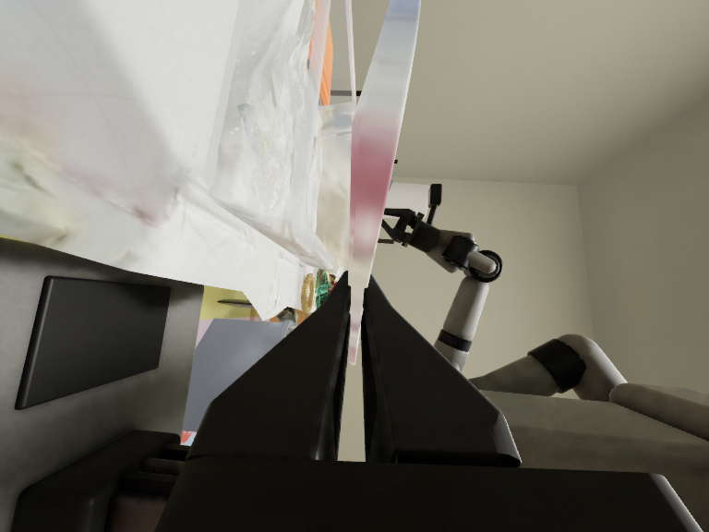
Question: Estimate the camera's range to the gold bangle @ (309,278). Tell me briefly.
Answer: Depth: 26.4 inches.

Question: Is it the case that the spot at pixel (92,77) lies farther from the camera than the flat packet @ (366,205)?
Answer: yes

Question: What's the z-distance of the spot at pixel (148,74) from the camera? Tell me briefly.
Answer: That's 7.3 inches.

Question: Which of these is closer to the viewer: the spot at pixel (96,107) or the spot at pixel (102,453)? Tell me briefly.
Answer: The spot at pixel (96,107) sits closer.

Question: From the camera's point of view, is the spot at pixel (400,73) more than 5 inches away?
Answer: no

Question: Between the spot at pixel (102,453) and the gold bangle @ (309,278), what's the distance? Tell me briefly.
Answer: Somewhere around 17.5 inches.

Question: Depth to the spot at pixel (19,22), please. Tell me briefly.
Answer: Roughly 4.7 inches from the viewpoint.

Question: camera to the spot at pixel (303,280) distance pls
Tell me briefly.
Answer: Depth: 26.0 inches.

